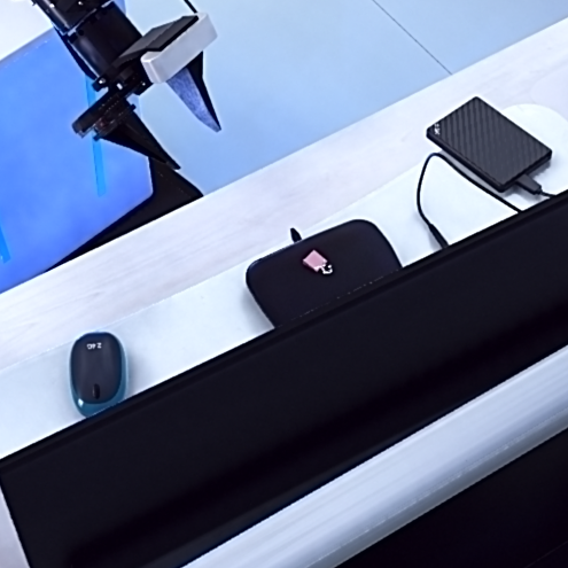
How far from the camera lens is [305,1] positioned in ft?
9.258

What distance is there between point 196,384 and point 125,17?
0.558 metres

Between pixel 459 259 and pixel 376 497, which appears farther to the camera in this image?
pixel 459 259

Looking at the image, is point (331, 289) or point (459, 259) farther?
point (331, 289)

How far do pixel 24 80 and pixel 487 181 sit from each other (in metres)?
0.782

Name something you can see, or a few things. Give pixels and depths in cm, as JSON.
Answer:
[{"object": "mouse", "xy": [92, 382], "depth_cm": 119.9}, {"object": "black portable hard drive", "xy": [503, 141], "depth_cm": 141.0}]

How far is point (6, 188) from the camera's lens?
1964 millimetres

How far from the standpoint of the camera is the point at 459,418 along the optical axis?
75.2cm

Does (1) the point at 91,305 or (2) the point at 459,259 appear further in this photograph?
(1) the point at 91,305

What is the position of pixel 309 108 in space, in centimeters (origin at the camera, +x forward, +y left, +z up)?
(262.0, -5.1, 35.2)

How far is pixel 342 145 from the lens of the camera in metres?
1.518

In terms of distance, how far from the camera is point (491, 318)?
897 millimetres

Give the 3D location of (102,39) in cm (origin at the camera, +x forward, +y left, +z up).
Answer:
(119.1, 16.6, 22.2)

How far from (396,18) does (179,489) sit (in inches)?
82.39

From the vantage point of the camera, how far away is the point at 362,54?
2.716 meters

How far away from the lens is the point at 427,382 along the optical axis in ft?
2.971

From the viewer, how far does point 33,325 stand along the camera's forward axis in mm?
1360

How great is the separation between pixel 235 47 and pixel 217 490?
78.34 inches
